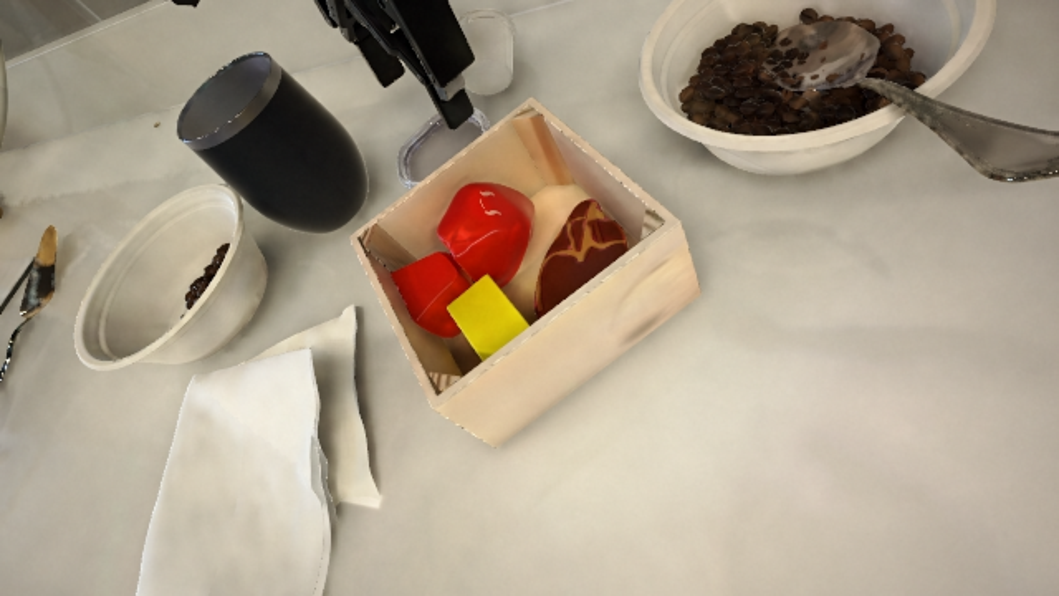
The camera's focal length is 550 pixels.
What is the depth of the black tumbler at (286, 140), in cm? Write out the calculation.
True size ≈ 8.3 cm
Edge pixels: (237, 193), (321, 104)
Size in the image = sqrt((321 - 237)^2 + (193 - 104)^2) = 122 px
Distance = focal length * true size / size in the image = 550 * 8.3 / 122 = 37.4 cm
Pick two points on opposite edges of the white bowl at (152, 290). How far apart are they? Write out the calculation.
True size ≈ 14.3 cm
Edge pixels: (76, 322), (259, 248)
Size in the image = sqrt((259 - 76)^2 + (322 - 248)^2) = 197 px
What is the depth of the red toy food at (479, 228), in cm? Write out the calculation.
True size ≈ 4.9 cm
Edge pixels: (445, 215), (526, 248)
Size in the image = sqrt((526 - 445)^2 + (248 - 215)^2) = 87 px
Distance = focal length * true size / size in the image = 550 * 4.9 / 87 = 31.0 cm
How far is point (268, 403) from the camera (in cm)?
31.8
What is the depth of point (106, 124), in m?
0.751
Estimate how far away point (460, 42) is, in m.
0.303
